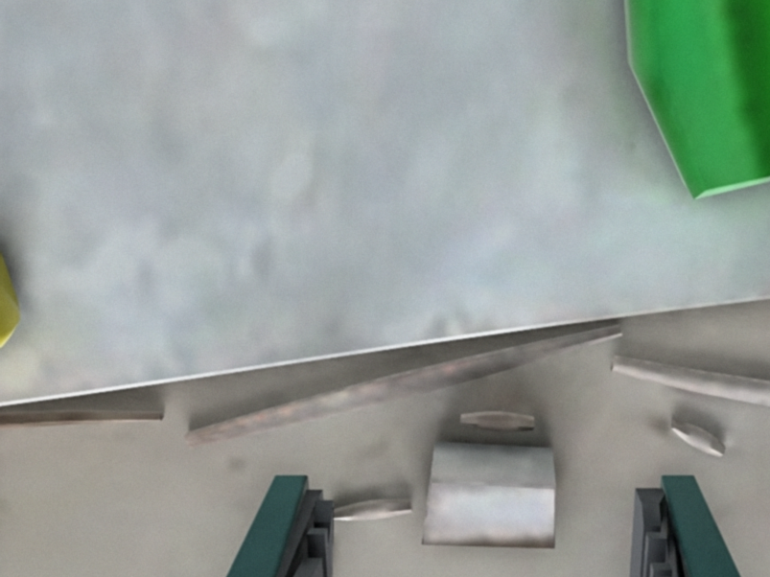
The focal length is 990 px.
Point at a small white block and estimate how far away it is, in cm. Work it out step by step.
Pixel: (508, 513)
Endpoints: (427, 493), (556, 497)
Size in the image = sqrt((556 - 427)**2 + (497 - 493)**2) = 129 px
Real size ~ 1.7 cm
Depth = focal length * real size / size in the image = 990 * 1.7 / 129 = 13.0 cm
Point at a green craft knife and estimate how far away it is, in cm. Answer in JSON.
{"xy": [729, 40], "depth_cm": 9.4}
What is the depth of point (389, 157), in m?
0.110
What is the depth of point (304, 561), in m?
0.108
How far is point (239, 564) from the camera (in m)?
0.105
